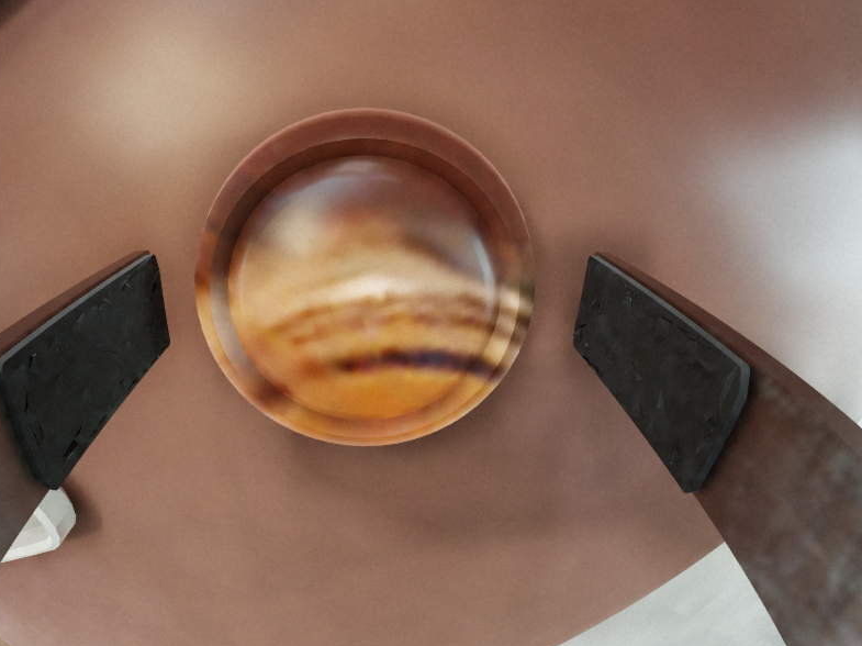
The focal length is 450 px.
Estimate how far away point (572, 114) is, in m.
0.10
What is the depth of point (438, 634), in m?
0.17
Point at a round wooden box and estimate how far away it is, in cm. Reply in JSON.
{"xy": [399, 300], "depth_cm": 7.2}
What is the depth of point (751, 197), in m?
0.10
